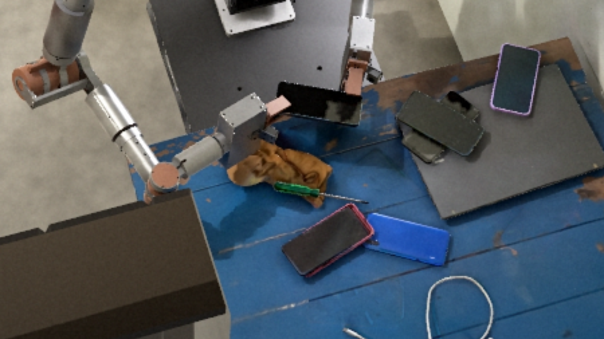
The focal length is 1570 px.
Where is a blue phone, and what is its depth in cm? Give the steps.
Location: (423, 243)
Edge pixels: (374, 231), (446, 250)
Size in pixels = √((446 - 374)² + (250 - 231)²) = 74 px
Real size ≈ 14.3 cm
Distance from the camera = focal length × real size / size in pixels = 1570 × 14.3 / 74 = 303.4 cm
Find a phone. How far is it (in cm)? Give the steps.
Location: (518, 70)
Edge pixels: (495, 76), (535, 83)
Size in pixels = √((535 - 495)² + (83 - 76)²) = 41 px
Real size ≈ 8.2 cm
Distance from the camera = focal length × real size / size in pixels = 1570 × 8.2 / 41 = 314.0 cm
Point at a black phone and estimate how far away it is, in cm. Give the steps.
Location: (415, 145)
Edge pixels: (407, 134), (437, 157)
Size in pixels = √((437 - 407)² + (157 - 134)²) = 38 px
Real size ≈ 7.5 cm
Distance from the camera = focal length × real size / size in pixels = 1570 × 7.5 / 38 = 309.9 cm
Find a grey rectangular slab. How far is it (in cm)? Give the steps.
Location: (454, 180)
Edge pixels: (417, 167), (582, 113)
Size in pixels = √((582 - 417)² + (167 - 113)²) = 174 px
Real size ≈ 36.3 cm
Distance from the camera = focal length × real size / size in pixels = 1570 × 36.3 / 174 = 327.5 cm
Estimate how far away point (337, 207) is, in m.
3.08
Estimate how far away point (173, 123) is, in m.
4.01
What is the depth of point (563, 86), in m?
3.21
